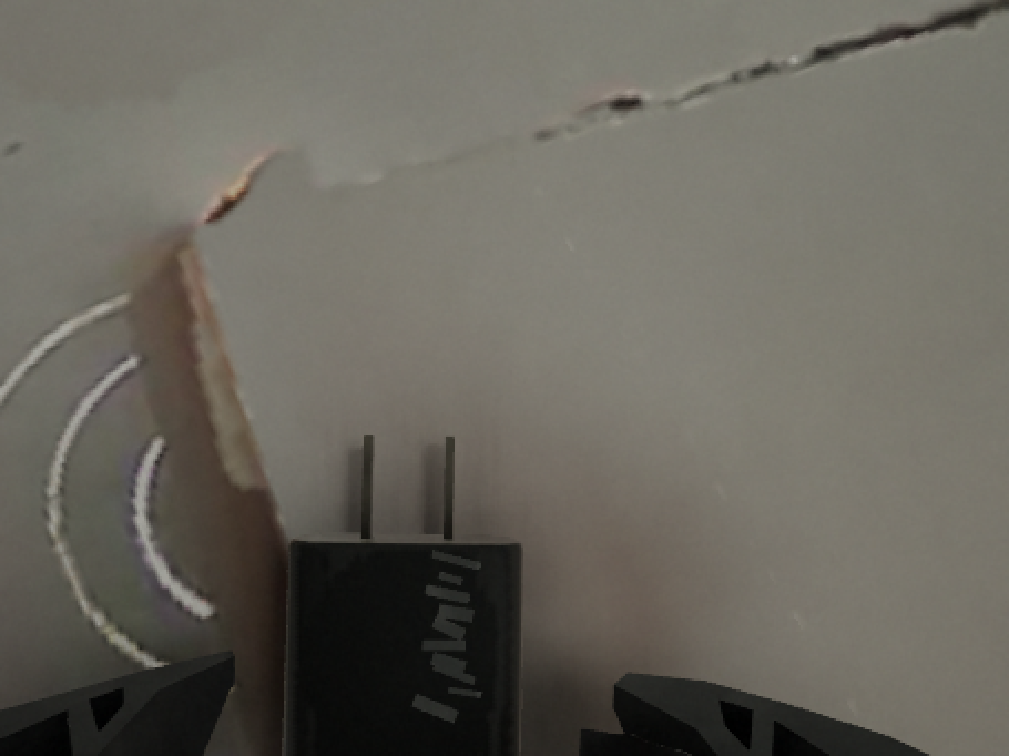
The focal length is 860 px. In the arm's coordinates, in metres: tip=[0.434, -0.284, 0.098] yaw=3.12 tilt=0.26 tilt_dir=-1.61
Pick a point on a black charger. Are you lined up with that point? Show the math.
Black charger: at (429, 677)
Going straight down, the gripper lands at: (418, 708)
Offset right in the image ~ 0.001 m
Offset up in the image ~ 0.004 m
Image right, in the arm's axes = (cos(yaw), sin(yaw)) = (cos(3.12), sin(3.12)) = (-1.000, 0.022)
Image up, in the arm's axes = (-sin(yaw), cos(yaw)) = (-0.022, -1.000)
Move = offset right * image right + offset up * image up = 0.001 * (-1.000, 0.022) + 0.004 * (-0.022, -1.000) = (-0.001, -0.004) m
Target = tip + move = (0.434, -0.284) + (-0.001, -0.004) = (0.433, -0.288) m
Length of the move = sqrt((-0.001)**2 + (-0.004)**2) = 0.004 m
Lined up (within 0.02 m)? 0.004 < 0.02, so yes
